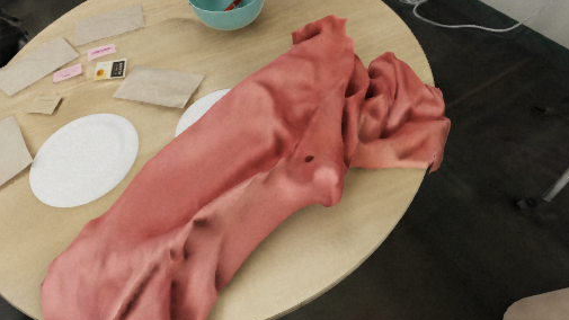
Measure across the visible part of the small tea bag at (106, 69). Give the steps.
True span ~ 6.7 cm
Endpoints: (94, 71), (125, 67)
Apparent span = sqrt((125 - 94)**2 + (71 - 67)**2) = 31 px
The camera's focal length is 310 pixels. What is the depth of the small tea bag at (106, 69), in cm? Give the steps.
Depth = focal length * true span / apparent span = 310 * 6.7 / 31 = 67.0 cm
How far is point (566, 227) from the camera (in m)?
1.085
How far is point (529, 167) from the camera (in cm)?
121.6
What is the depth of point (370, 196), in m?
0.458
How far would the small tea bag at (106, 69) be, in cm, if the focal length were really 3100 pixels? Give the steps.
Depth = focal length * true span / apparent span = 3100 * 6.7 / 31 = 670.0 cm
